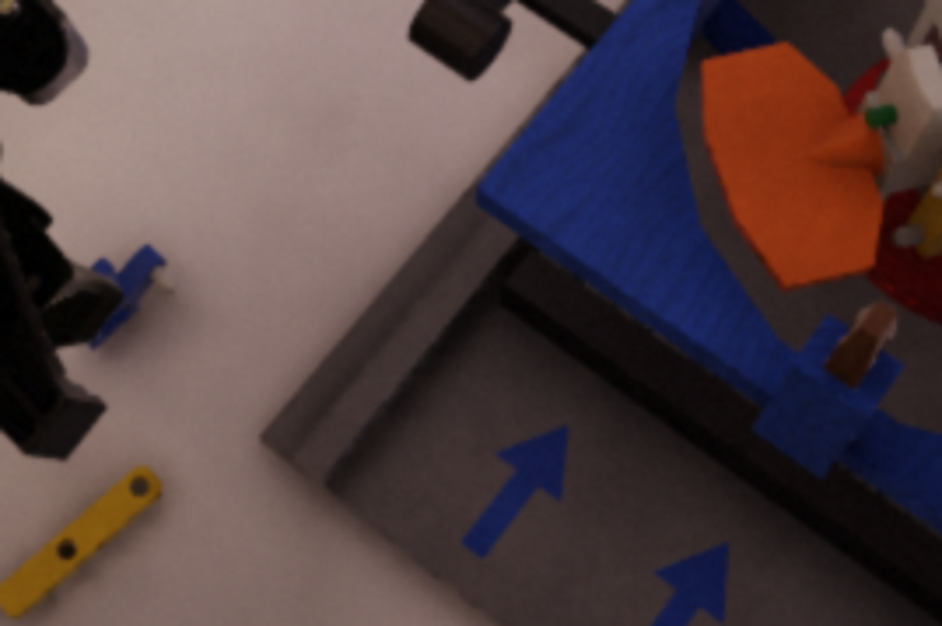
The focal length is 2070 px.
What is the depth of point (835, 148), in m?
0.614
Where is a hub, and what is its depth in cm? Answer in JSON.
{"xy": [845, 183], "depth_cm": 61.3}
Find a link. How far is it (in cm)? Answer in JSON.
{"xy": [36, 585], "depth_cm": 73.0}
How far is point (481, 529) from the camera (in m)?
0.739
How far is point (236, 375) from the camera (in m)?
0.774
